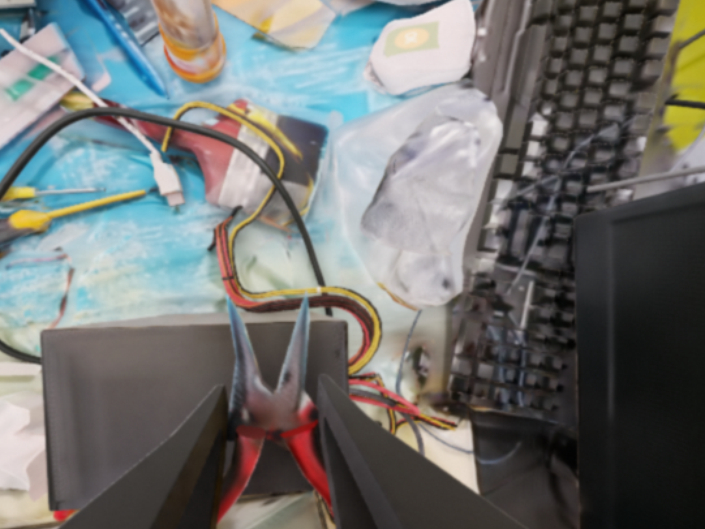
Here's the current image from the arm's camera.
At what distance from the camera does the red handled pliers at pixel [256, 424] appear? 96 mm
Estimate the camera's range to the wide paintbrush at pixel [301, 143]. 307 mm
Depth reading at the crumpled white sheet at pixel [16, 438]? 177 mm
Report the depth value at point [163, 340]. 125 mm
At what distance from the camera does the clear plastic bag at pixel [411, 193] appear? 210 mm
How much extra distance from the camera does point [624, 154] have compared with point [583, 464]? 74 mm
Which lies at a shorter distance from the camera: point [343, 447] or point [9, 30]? point [343, 447]
